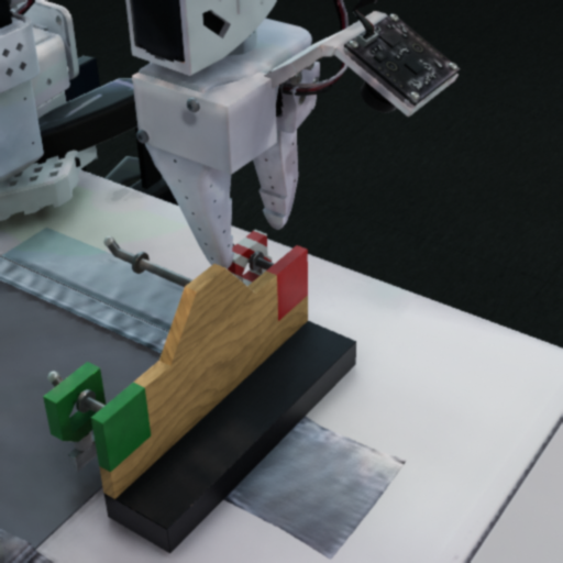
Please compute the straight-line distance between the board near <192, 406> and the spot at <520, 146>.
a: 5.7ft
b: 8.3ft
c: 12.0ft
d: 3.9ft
a
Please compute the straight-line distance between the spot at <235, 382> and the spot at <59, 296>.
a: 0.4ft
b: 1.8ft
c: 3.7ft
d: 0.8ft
a
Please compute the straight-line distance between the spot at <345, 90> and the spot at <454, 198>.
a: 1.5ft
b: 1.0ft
a
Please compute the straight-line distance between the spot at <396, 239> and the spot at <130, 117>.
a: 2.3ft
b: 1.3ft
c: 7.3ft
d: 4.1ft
d
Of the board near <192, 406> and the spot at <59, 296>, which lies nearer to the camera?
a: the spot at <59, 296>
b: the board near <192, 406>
b
